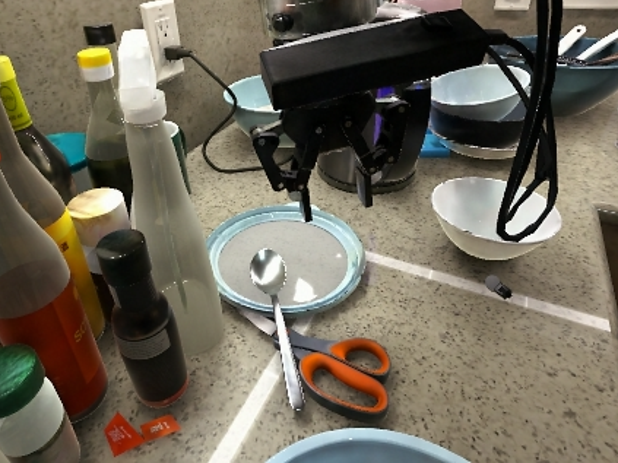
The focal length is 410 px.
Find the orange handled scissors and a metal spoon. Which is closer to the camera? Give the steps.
Orange handled scissors: pixel (335, 352), depth ~ 36.1 cm
Metal spoon: pixel (260, 266), depth ~ 47.0 cm
Depths: 36.1 < 47.0
Closer: orange handled scissors
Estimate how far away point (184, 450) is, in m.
0.312
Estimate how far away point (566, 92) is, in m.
0.729
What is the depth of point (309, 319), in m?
0.412
